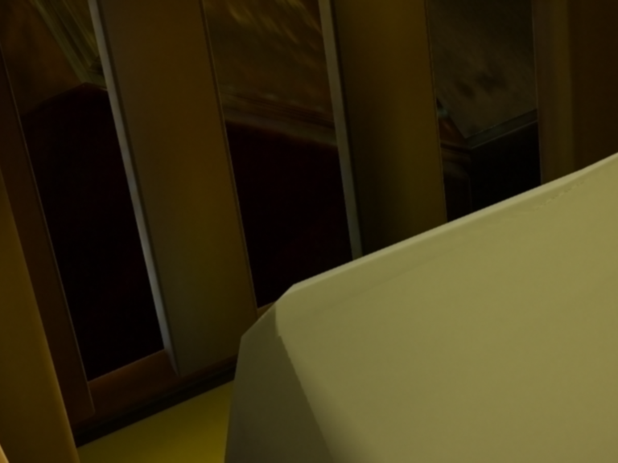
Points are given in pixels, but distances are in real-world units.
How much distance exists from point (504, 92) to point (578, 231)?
4.142 ft

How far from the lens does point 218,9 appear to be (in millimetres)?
2025

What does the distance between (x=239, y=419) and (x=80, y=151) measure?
0.842 metres

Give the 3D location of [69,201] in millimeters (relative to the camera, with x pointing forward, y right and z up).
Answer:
(1923, -141, 18)

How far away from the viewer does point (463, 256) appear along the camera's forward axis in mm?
1047

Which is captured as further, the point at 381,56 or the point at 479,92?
the point at 479,92

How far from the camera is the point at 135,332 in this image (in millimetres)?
2047

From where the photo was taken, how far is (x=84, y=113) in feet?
6.138

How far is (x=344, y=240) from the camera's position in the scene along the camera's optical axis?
2078mm

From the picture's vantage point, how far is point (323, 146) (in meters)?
1.997

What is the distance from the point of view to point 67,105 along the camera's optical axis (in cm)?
185.9

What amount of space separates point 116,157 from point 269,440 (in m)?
0.887

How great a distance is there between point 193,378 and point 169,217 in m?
0.097

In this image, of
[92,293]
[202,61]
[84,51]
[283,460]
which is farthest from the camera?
[92,293]

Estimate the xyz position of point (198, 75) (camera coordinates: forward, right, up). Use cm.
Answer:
(110.8, -3.8, 5.3)

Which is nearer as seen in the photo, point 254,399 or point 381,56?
point 254,399

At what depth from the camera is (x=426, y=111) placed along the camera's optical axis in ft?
3.869

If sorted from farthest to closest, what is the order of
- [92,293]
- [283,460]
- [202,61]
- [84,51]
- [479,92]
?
[479,92] → [92,293] → [84,51] → [202,61] → [283,460]

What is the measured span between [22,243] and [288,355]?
143 mm

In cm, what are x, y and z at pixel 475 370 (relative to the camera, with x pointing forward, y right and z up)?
(102.2, 5.2, -4.4)

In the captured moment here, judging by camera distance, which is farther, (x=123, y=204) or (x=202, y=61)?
(x=123, y=204)

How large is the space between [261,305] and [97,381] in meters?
0.851

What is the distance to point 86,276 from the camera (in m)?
1.983
